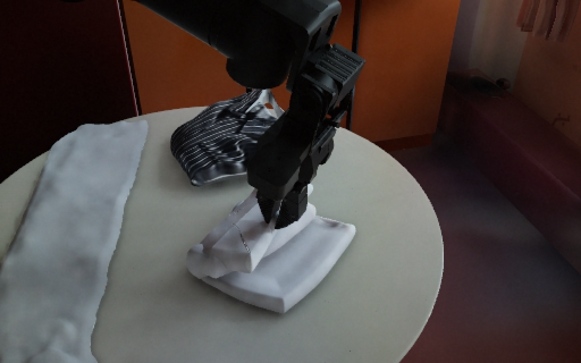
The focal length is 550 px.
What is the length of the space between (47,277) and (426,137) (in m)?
1.885

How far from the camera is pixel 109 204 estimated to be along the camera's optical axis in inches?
37.15

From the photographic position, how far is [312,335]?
2.425 ft

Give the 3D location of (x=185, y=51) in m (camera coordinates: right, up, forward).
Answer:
(-0.356, 0.440, 1.862)

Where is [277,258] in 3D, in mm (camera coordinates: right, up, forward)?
(-20, -116, 833)

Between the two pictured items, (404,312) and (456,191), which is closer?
(404,312)

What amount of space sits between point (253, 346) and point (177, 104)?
1383mm

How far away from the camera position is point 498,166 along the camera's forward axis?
212.2 cm

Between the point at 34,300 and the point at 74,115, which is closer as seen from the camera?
the point at 34,300

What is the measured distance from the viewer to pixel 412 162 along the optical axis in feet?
7.617

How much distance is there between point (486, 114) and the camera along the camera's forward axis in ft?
7.186

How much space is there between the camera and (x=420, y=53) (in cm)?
212.3

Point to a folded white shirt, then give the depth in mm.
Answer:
[221,256], 759 mm

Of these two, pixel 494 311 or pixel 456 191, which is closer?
pixel 494 311

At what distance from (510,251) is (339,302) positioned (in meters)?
1.299

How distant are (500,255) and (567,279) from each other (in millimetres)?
214

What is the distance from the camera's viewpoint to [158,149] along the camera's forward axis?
110.8 cm

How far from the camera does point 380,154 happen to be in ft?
3.597
